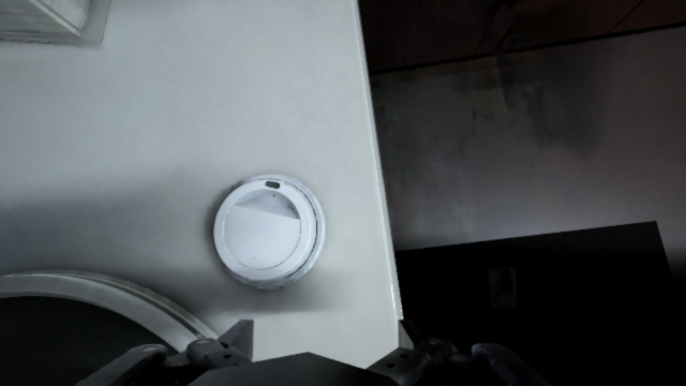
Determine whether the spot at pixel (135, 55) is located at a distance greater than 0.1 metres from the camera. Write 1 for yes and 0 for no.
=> 1
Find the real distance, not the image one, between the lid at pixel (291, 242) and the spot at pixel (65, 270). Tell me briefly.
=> 0.191 metres or so.
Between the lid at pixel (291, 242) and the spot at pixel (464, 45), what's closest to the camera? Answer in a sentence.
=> Pretty sure it's the lid at pixel (291, 242).
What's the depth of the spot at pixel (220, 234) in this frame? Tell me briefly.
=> Around 0.249 metres.
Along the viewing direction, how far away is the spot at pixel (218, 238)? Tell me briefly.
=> Depth: 0.249 metres.
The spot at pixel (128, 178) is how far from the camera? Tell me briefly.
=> 0.286 metres from the camera.
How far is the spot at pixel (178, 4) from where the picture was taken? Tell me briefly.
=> 0.311 metres or so.
